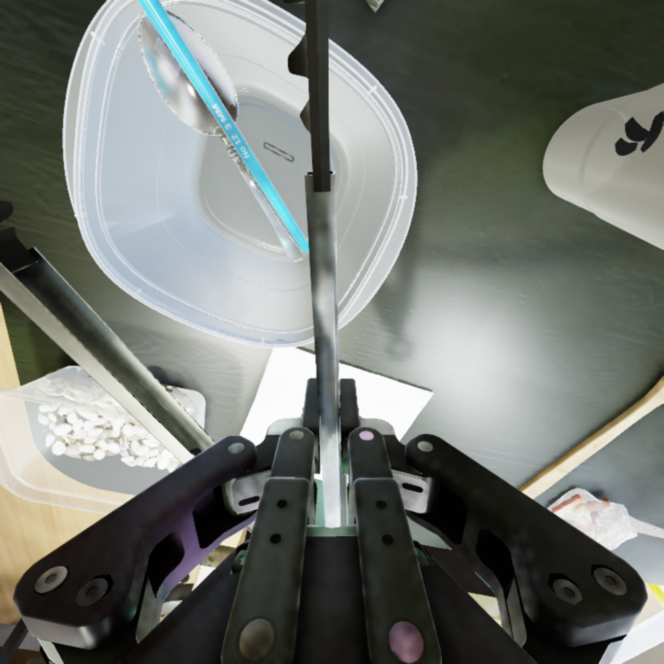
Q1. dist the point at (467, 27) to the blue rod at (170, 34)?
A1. ~171 mm.

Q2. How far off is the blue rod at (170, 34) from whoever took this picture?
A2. ~138 mm.

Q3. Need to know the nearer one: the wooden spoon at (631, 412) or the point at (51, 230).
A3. The point at (51, 230).

